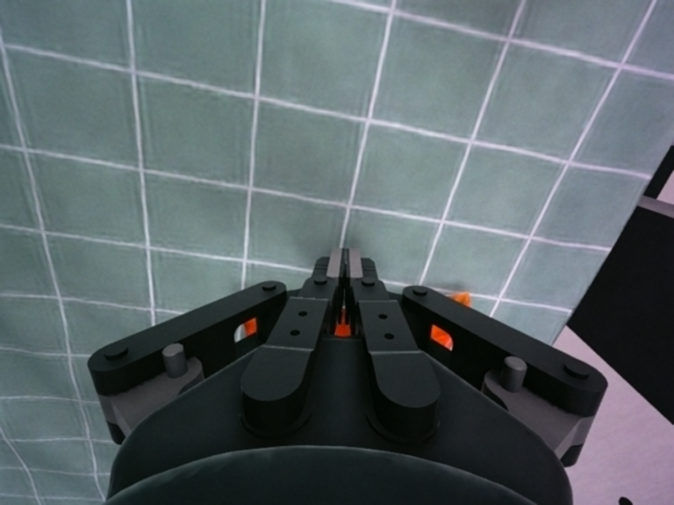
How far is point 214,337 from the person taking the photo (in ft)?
0.304

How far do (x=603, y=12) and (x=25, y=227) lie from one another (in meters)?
0.261

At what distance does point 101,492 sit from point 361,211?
0.294 metres

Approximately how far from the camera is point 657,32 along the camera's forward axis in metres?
0.121

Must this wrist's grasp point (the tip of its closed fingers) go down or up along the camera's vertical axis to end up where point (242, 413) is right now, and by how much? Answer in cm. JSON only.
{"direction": "down", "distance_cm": 2.3}

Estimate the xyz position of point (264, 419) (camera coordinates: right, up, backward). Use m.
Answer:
(-0.013, -0.031, -0.058)

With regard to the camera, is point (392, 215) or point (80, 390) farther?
point (80, 390)

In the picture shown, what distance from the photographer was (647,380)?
0.878 feet

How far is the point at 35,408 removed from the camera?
197 millimetres

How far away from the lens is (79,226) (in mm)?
150

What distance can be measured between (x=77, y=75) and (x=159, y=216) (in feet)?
0.199

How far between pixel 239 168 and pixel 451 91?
97 millimetres

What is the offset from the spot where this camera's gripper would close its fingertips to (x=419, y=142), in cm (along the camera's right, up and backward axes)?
(3.3, 5.8, 1.6)

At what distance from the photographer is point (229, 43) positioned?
121 mm

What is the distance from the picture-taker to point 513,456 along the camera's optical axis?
5.6 centimetres

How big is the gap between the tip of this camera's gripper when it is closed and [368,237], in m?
0.021

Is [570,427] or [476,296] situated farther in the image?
[476,296]

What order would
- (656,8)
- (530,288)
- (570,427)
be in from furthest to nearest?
(530,288), (656,8), (570,427)

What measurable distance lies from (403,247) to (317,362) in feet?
0.319

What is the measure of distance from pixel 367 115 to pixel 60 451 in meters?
0.294

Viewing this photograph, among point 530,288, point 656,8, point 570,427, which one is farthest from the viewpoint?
point 530,288

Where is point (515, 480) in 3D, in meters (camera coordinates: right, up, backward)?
(0.030, -0.038, -0.052)

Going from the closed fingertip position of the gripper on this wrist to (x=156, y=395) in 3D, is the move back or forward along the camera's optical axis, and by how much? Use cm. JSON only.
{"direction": "back", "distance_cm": 8.0}

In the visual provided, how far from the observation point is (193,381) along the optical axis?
0.267 feet

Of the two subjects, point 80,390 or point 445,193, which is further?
point 80,390

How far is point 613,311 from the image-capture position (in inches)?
12.00

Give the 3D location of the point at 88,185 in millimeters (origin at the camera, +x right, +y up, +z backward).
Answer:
(-112, 30, -142)
